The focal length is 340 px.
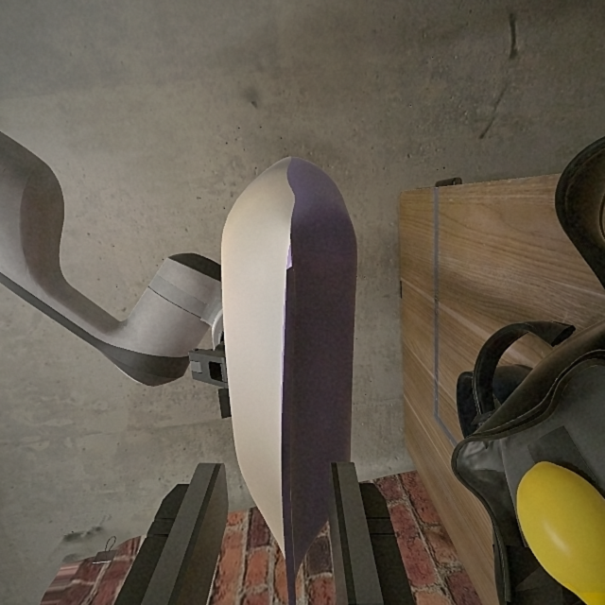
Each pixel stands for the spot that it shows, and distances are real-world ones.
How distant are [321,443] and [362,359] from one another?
0.837 metres

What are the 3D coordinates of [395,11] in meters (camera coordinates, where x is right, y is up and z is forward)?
(0.200, 0.626, 0.739)

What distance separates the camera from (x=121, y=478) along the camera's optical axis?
41.67 inches

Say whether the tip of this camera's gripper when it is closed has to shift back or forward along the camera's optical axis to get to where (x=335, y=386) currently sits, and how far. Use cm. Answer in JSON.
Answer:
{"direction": "forward", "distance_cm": 4.9}

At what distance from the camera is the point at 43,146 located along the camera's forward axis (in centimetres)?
79.9

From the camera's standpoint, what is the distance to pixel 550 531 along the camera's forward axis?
0.226 m

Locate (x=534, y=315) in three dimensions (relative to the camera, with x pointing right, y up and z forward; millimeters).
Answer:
(274, -15, 406)

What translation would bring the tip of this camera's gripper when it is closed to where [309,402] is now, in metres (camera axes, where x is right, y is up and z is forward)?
(0.010, 0.017, 0.040)

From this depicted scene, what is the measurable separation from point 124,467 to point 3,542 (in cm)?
50.8

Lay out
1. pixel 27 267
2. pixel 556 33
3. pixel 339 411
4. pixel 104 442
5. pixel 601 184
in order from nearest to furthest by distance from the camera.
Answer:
pixel 339 411, pixel 601 184, pixel 27 267, pixel 556 33, pixel 104 442

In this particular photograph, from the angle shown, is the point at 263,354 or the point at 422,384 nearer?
the point at 263,354

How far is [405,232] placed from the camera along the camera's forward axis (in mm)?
830

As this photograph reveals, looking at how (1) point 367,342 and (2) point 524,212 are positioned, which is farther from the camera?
(1) point 367,342

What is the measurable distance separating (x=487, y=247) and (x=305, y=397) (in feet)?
1.492

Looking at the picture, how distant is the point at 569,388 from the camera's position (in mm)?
265

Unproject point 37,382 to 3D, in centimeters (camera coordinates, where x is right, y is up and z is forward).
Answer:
(-74.2, -22.4, 96.1)

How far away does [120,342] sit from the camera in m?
0.415

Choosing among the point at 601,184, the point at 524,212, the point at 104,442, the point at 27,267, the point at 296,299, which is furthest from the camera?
the point at 104,442

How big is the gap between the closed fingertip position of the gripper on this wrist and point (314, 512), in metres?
0.072

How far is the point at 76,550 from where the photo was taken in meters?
1.130

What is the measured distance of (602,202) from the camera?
275mm

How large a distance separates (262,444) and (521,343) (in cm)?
41.3

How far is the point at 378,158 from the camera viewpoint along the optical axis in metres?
0.819

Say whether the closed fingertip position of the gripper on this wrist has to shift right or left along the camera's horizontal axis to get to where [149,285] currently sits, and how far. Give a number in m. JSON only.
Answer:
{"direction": "left", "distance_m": 0.187}

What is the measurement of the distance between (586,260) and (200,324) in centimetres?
40.0

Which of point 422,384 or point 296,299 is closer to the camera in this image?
point 296,299

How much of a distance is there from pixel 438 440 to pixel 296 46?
922mm
